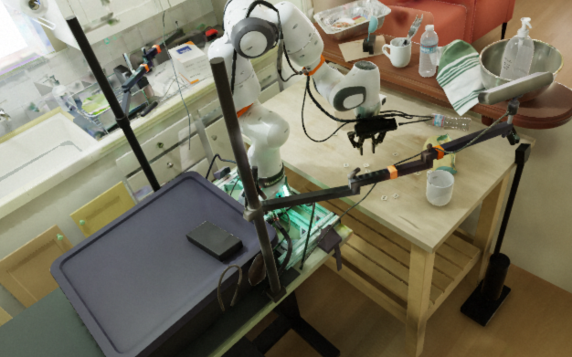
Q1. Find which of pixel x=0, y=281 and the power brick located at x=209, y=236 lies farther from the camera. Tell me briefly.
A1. Farther: pixel x=0, y=281

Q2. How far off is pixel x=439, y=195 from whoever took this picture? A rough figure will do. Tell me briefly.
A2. It's 4 ft away.

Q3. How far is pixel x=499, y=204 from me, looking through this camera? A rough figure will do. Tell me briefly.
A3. The camera is 6 ft from pixel x=499, y=204.

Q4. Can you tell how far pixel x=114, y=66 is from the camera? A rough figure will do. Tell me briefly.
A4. About 8 ft from the camera.

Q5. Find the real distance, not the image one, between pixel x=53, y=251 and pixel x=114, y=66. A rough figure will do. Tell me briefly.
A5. Somewhere around 4 ft.

